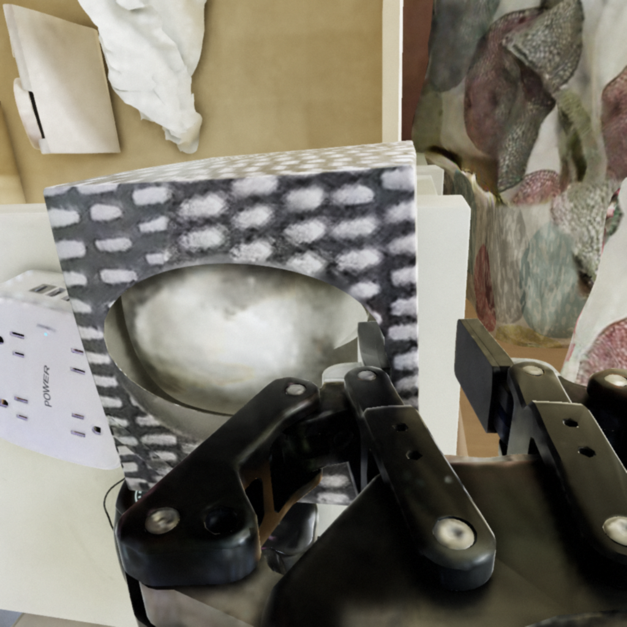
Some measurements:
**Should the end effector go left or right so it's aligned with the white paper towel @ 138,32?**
I'm going with left.

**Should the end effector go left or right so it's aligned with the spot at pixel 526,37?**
I'm going with right.

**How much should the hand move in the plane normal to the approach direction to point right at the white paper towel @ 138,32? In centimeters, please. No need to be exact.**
You'd move 17 cm to the left and 13 cm up.

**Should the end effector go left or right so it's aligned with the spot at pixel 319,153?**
I'm going with left.

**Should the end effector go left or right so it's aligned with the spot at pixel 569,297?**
I'm going with right.

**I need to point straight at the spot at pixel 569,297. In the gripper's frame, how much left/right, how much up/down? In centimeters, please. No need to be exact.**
The sideways and vertical offset from the gripper's axis to the spot at pixel 569,297 is 19 cm to the right and 8 cm down.

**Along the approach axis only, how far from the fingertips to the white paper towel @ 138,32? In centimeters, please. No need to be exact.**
25 cm in the pointing direction.

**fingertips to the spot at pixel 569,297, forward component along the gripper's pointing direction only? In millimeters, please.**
The spot at pixel 569,297 is 270 mm ahead.

